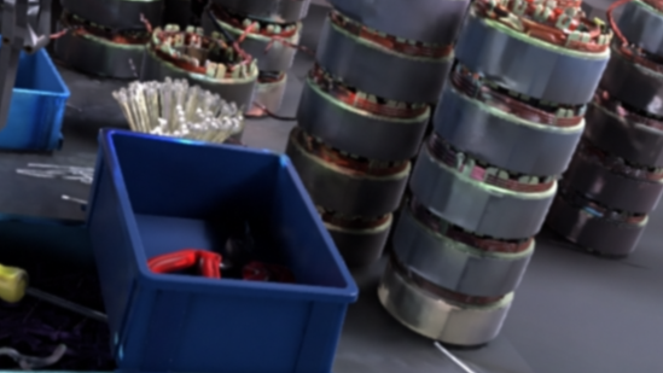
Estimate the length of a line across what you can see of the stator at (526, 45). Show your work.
True span ≈ 12.1 cm
Opposite edges: (456, 41), (609, 50)
Span in pixels = √((609 - 456)² + (50 - 41)²) = 153 px
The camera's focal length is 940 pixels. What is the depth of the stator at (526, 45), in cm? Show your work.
Distance = focal length × true span / span in pixels = 940 × 12.1 / 153 = 74.3 cm
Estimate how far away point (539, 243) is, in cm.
110.9
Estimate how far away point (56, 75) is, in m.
0.947
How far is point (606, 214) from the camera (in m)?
1.101
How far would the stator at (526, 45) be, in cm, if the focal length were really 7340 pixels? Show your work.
Distance = focal length × true span / span in pixels = 7340 × 12.1 / 153 = 580.5 cm
